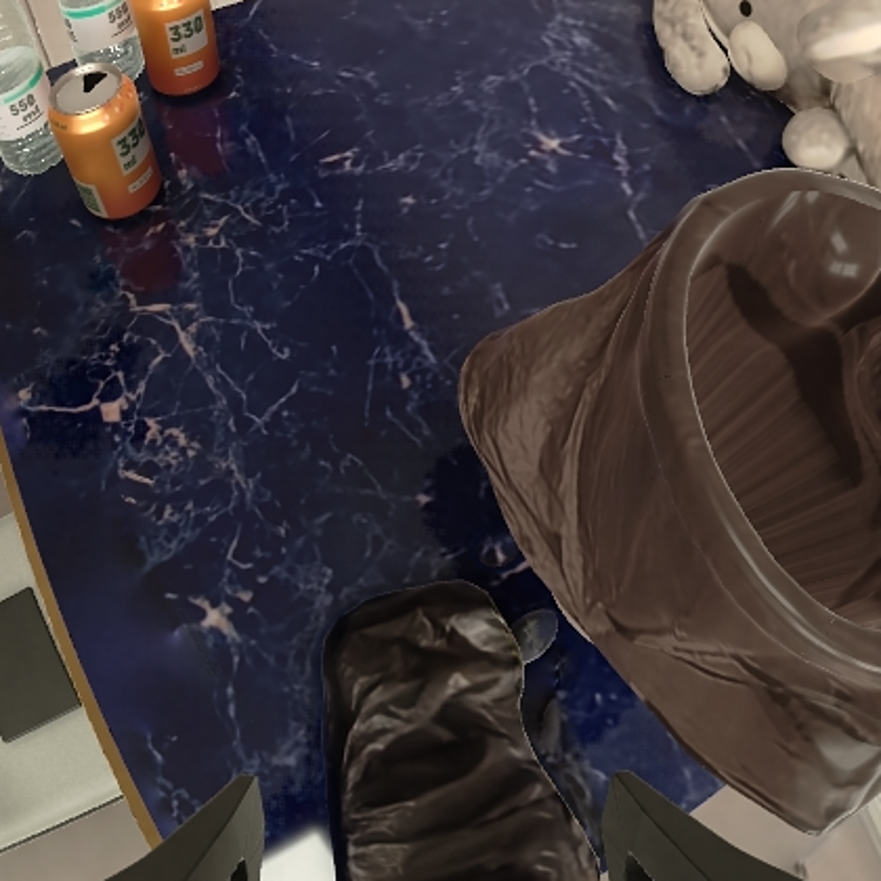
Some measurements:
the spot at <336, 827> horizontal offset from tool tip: left: 5cm
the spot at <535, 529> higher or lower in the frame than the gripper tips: higher
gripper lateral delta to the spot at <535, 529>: right: 6cm
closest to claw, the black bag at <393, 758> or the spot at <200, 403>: the black bag at <393, 758>
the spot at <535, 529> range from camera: 33cm
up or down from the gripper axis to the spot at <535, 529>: down
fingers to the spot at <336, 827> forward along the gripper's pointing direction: 19cm
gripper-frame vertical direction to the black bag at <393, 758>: down
